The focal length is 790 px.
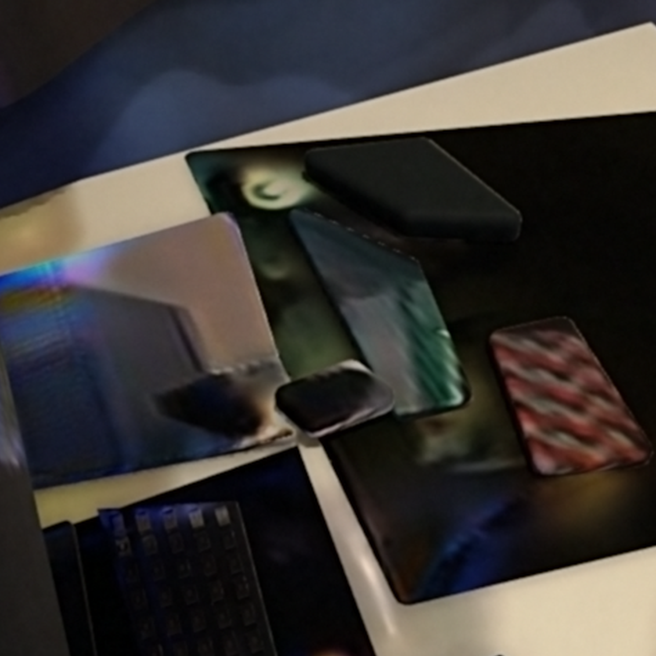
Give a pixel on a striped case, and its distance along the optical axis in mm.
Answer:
(568, 417), 466 mm

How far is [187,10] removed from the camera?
1.918 feet

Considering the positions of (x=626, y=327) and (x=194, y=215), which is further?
(x=194, y=215)

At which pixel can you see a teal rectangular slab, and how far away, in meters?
(422, 371), 0.494 meters

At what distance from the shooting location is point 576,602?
41.7cm

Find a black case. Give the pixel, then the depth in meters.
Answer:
(457, 198), 0.563 meters

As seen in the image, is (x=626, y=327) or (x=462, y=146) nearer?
(x=626, y=327)

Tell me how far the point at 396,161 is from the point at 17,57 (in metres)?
0.269

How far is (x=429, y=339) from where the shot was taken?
0.509m

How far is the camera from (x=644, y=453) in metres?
0.448

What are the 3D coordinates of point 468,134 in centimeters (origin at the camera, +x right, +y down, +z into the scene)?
(11.7, -16.1, 64.6)

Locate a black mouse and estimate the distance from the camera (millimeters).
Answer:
[334, 397], 470 millimeters

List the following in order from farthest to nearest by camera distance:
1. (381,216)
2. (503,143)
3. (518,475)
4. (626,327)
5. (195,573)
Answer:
(503,143) → (381,216) → (626,327) → (518,475) → (195,573)

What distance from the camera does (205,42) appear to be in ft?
2.001

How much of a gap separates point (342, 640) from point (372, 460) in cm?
10.5

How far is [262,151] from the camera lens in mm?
652

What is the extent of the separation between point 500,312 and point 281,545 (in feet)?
0.705

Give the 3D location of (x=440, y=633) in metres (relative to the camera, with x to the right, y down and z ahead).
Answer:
(0.059, 0.159, 0.413)

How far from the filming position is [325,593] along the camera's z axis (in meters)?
0.427

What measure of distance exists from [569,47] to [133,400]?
1.660 feet

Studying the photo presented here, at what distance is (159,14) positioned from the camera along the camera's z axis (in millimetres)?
577
